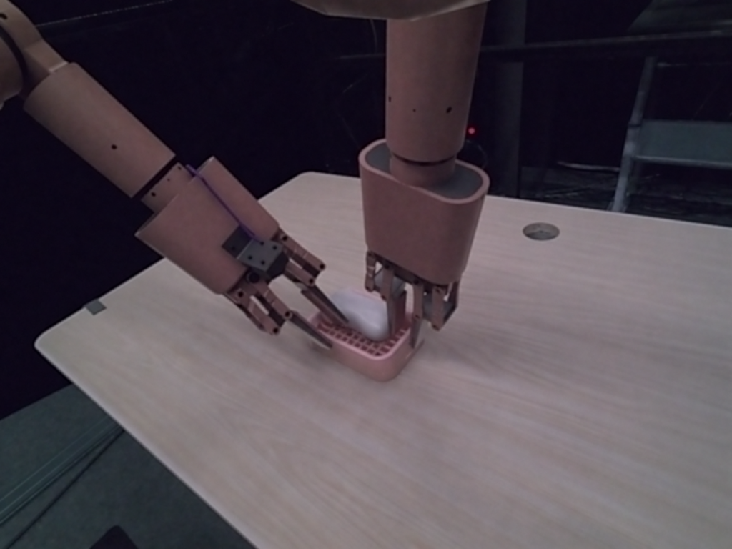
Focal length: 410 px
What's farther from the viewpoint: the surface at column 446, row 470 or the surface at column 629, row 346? the surface at column 629, row 346
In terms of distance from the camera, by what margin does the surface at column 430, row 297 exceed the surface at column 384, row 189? 9.4 cm
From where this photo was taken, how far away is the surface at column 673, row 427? 33.8 cm
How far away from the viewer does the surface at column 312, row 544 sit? 31.2 cm
